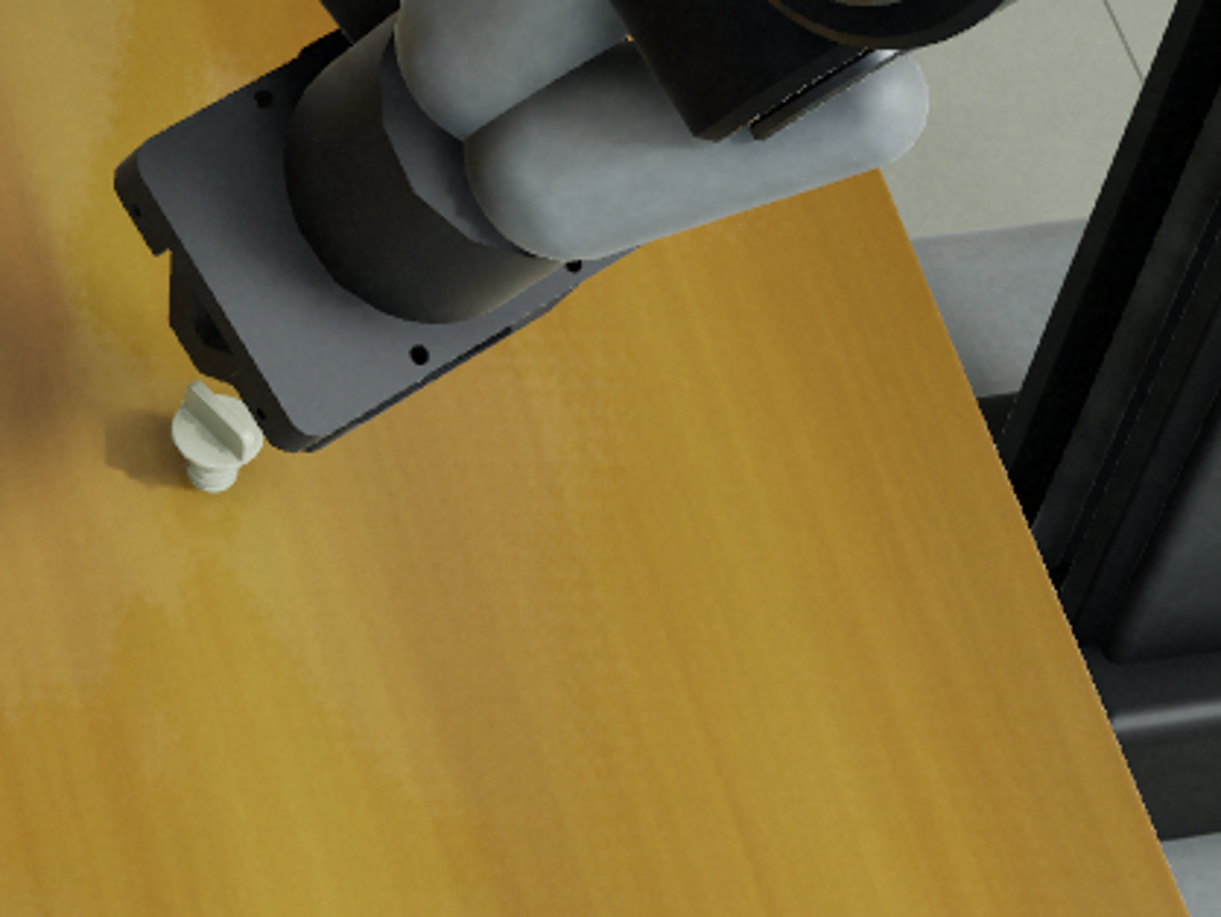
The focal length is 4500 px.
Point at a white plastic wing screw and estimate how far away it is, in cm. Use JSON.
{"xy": [197, 433], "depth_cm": 97.9}
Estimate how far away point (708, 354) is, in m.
1.04
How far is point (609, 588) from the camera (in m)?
0.99
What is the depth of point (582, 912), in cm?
94.4
